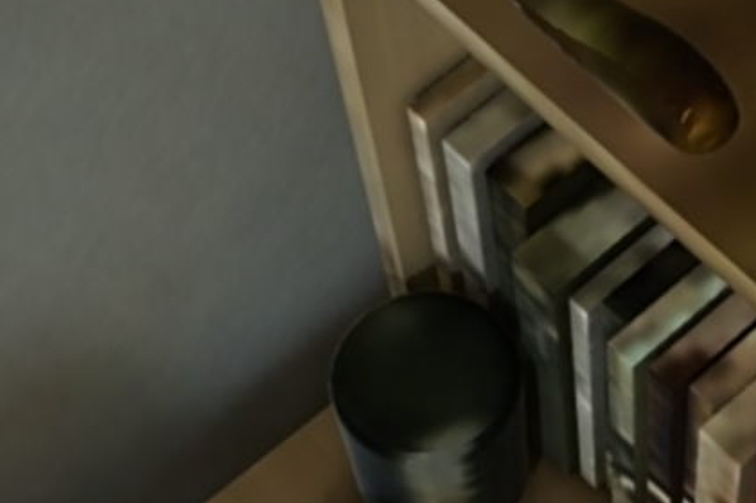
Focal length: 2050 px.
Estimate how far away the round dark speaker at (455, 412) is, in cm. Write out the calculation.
Physical span ≈ 10.8 cm
Opposite edges: (346, 445), (524, 392)
Span in pixels = √((524 − 346)² + (445 − 392)²) = 186 px
Depth = focal length × physical span / span in pixels = 2050 × 10.8 / 186 = 119.0 cm
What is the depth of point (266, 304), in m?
1.375
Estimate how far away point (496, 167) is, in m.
1.085
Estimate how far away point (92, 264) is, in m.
1.194
